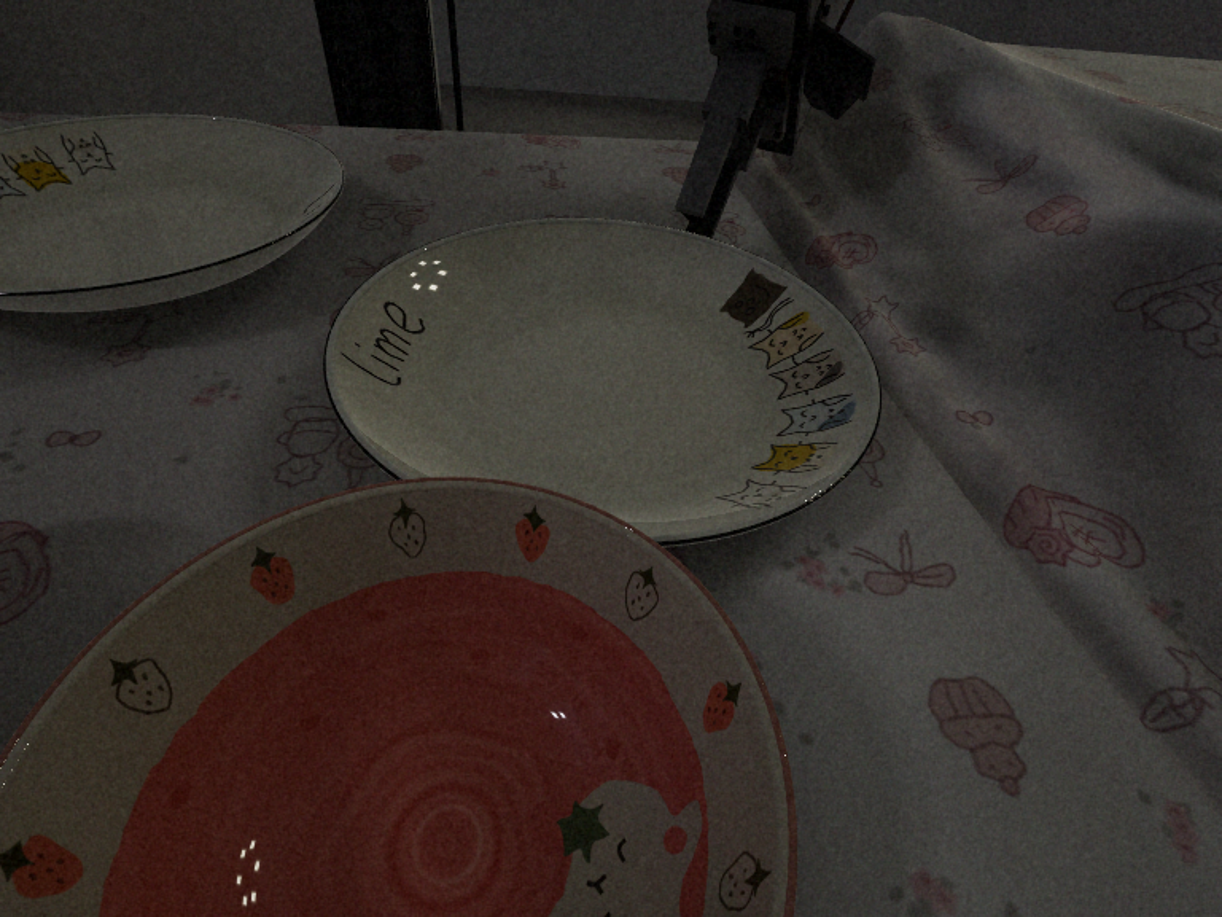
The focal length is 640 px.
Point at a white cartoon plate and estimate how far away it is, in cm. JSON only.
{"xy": [556, 371], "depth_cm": 26.8}
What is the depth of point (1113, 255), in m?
0.259
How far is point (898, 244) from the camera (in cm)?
33.4
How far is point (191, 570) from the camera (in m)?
0.125
